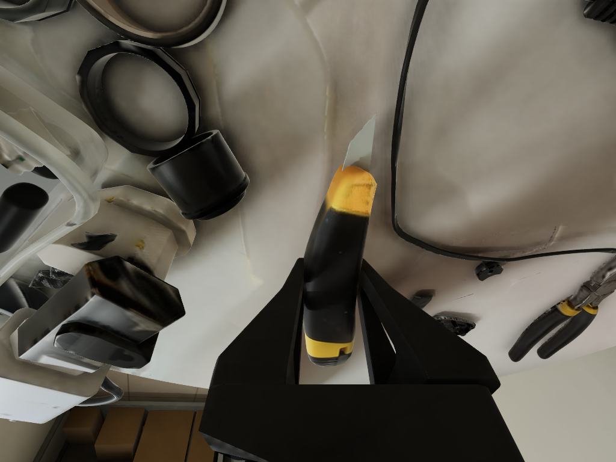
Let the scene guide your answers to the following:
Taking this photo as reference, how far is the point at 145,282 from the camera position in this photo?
3.49 inches

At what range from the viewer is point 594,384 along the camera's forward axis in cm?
100.7

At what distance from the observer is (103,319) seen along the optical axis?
8.3cm

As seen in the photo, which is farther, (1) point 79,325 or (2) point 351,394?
(1) point 79,325

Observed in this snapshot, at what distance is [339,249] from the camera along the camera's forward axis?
0.375 ft

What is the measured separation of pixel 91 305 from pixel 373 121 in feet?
0.363

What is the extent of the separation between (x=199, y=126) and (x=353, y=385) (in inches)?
4.50

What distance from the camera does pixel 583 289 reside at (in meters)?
0.226

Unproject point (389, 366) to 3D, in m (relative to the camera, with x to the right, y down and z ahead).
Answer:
(0.036, 0.059, 0.115)

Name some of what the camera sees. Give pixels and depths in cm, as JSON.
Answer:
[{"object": "short black cylinder", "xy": [193, 188], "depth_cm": 9.9}, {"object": "black ring", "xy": [132, 144], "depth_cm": 10.9}, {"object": "black cord", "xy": [411, 40], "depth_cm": 9.2}, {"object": "black handled pliers", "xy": [574, 306], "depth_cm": 23.3}]

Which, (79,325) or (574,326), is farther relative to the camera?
(574,326)

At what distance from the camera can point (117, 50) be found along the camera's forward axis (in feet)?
0.293

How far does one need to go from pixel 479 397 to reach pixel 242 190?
10.0 cm

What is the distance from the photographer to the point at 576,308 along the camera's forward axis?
0.762 feet

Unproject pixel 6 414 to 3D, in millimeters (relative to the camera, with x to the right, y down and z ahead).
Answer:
(-139, 85, 121)

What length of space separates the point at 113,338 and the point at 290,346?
61mm

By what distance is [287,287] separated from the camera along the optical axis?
10.7 cm

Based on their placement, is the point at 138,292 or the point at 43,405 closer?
the point at 138,292
